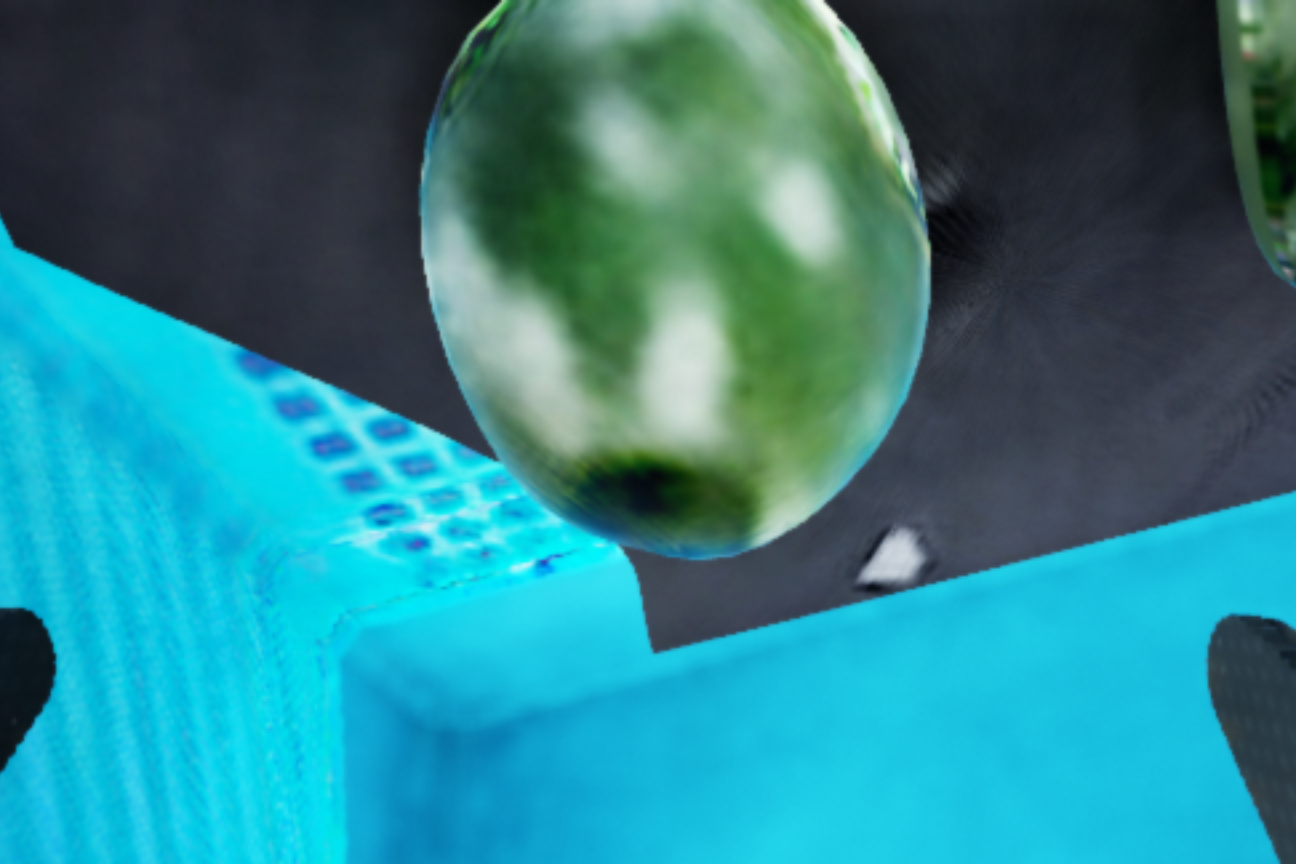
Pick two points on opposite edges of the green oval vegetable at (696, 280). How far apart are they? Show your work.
Physical size ≈ 5.9 cm
Opposite edges: (426, 280), (930, 280)
Size in pixels = 930 - 426 = 504 px
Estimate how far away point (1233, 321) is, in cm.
18.5
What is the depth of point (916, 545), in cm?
22.0
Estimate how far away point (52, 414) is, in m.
0.144
